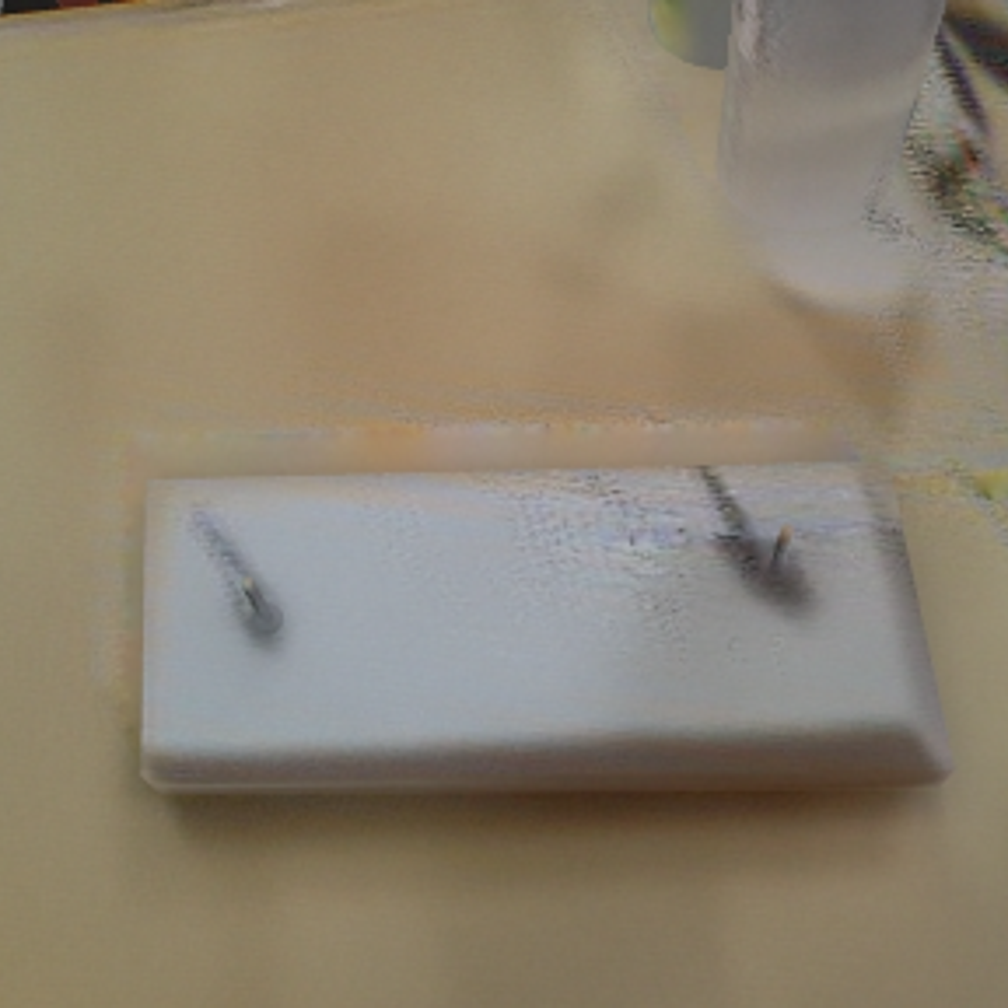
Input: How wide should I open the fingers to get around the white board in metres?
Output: 0.095
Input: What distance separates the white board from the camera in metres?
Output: 0.327
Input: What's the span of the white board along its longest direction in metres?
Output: 0.217
